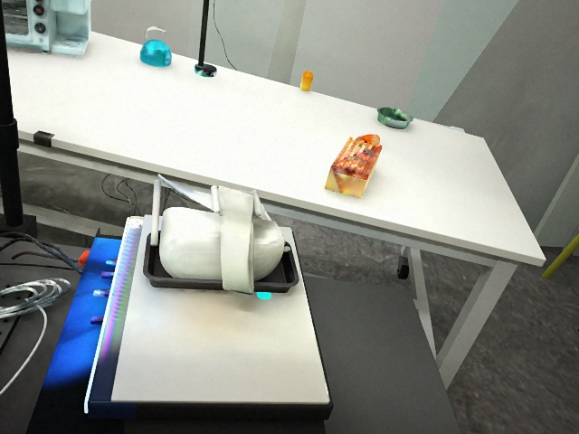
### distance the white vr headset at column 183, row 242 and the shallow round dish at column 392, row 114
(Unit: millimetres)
1381 mm

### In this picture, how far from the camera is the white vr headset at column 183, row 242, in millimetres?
It's about 718 mm away.

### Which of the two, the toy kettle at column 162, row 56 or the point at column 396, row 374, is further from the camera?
The toy kettle at column 162, row 56 sits farther back.

